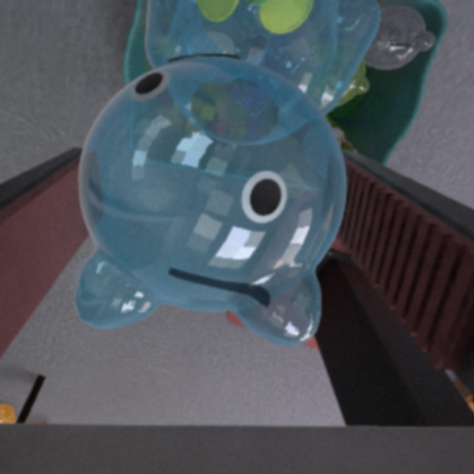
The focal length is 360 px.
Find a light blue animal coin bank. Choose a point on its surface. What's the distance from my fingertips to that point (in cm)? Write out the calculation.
Where the fingertips would meet: at (212, 177), depth: about 12.3 cm
Light blue animal coin bank: at (200, 138), depth: about 7.4 cm
Ahead = object depth - fingertip depth = 7.4 - 12.3 = -4.9 cm
Right of the fingertips: about -0.3 cm
Down from the fingertips: about 0.0 cm
Total distance = sqrt(ahead^2 + right^2 + down^2) = sqrt((-4.9)^2 + (-0.3)^2 + 0.0^2) = 4.9 cm
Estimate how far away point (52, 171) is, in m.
0.087
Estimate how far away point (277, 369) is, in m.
1.183
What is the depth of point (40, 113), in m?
0.759
